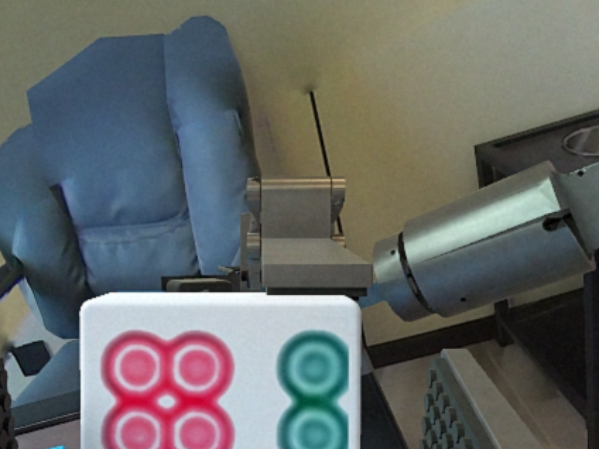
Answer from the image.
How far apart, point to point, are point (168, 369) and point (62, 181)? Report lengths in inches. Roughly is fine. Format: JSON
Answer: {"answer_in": 43}
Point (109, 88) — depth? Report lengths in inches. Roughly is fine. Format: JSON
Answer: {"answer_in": 46}
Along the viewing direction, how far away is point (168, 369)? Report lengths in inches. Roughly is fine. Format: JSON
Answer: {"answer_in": 5}
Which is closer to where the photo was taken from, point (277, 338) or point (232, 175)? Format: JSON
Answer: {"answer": "point (277, 338)"}
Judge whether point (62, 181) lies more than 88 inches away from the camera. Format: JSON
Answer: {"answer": false}
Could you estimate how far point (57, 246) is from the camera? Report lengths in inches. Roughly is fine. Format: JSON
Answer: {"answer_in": 49}
